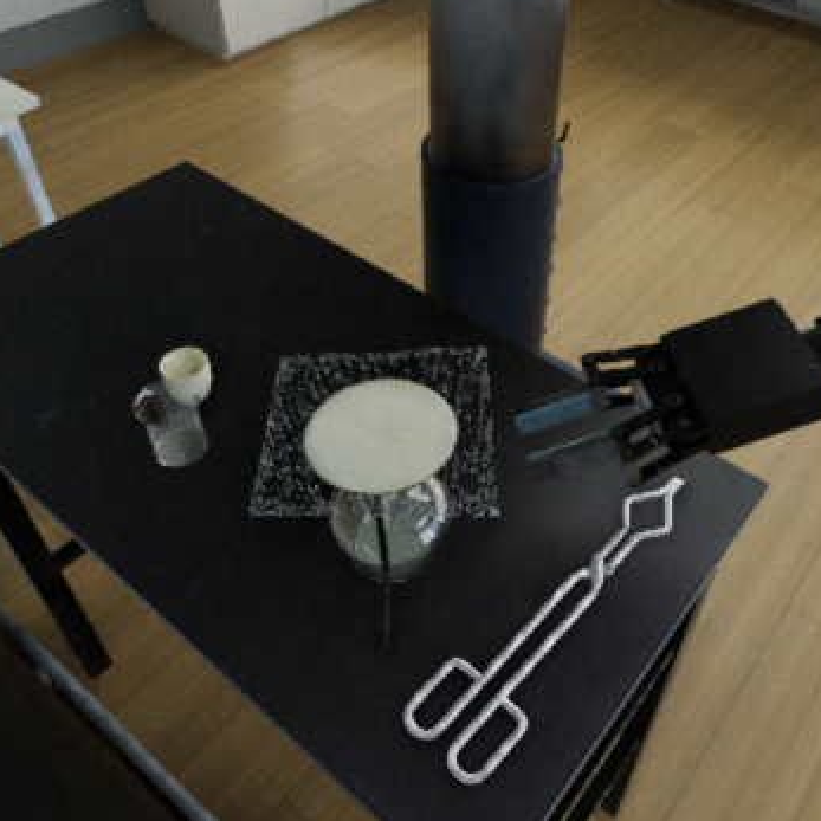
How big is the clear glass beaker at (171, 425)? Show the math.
Physical size ≈ 7.4 cm
Opposite edges: (161, 381), (182, 466)
Apparent size = √((182 − 161)² + (466 − 381)²) = 88 px
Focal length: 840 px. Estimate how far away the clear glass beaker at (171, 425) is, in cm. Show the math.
Distance = focal length × physical size / apparent size = 840 × 7.4 / 88 = 70.6 cm
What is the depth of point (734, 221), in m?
2.359
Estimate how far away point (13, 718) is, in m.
1.280
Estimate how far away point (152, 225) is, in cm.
97.3
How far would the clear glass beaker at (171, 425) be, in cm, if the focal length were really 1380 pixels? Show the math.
Distance = focal length × physical size / apparent size = 1380 × 7.4 / 88 = 116.0 cm
